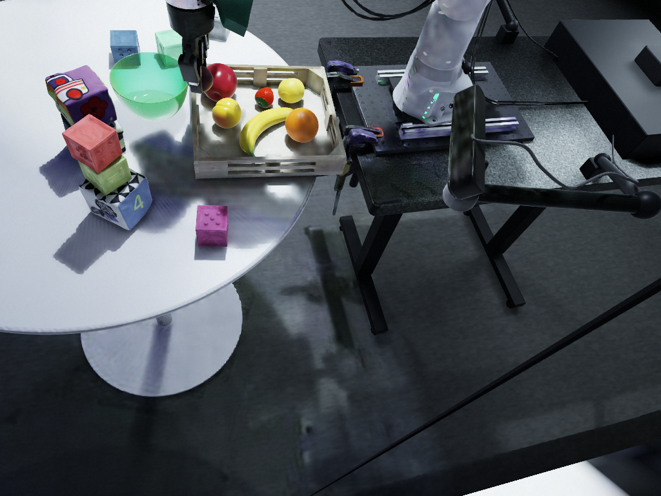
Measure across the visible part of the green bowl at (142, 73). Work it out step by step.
Real size ≈ 15.2 cm
Edges: (136, 53), (164, 120)
Apparent size = sqrt((164 - 136)^2 + (120 - 53)^2) = 73 px
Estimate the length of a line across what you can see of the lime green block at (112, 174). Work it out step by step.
Real size ≈ 7.5 cm
Edges: (85, 178), (130, 172)
Apparent size = sqrt((130 - 85)^2 + (178 - 172)^2) = 45 px
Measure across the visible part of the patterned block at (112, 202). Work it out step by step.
Real size ≈ 10.8 cm
Edges: (89, 209), (150, 193)
Apparent size = sqrt((150 - 89)^2 + (209 - 193)^2) = 63 px
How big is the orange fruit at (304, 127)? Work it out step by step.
Real size ≈ 7.1 cm
Edges: (289, 113), (314, 137)
Apparent size = sqrt((314 - 289)^2 + (137 - 113)^2) = 35 px
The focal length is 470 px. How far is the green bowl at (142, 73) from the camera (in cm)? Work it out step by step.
Depth = focal length * real size / apparent size = 470 * 15.2 / 73 = 97.9 cm
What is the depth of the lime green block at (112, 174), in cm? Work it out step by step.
Depth = focal length * real size / apparent size = 470 * 7.5 / 45 = 78.3 cm
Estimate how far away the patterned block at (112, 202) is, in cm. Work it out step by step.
Depth = focal length * real size / apparent size = 470 * 10.8 / 63 = 80.6 cm
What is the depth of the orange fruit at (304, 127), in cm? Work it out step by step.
Depth = focal length * real size / apparent size = 470 * 7.1 / 35 = 95.3 cm
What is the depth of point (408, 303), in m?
2.092
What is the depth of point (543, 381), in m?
2.003
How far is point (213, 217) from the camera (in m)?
0.837
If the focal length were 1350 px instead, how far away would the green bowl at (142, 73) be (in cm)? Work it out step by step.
Depth = focal length * real size / apparent size = 1350 * 15.2 / 73 = 281.1 cm
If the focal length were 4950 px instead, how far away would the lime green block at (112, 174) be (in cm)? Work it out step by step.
Depth = focal length * real size / apparent size = 4950 * 7.5 / 45 = 825.0 cm
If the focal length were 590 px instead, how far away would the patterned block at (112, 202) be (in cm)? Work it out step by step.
Depth = focal length * real size / apparent size = 590 * 10.8 / 63 = 101.1 cm
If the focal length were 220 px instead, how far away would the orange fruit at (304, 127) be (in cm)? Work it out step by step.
Depth = focal length * real size / apparent size = 220 * 7.1 / 35 = 44.6 cm
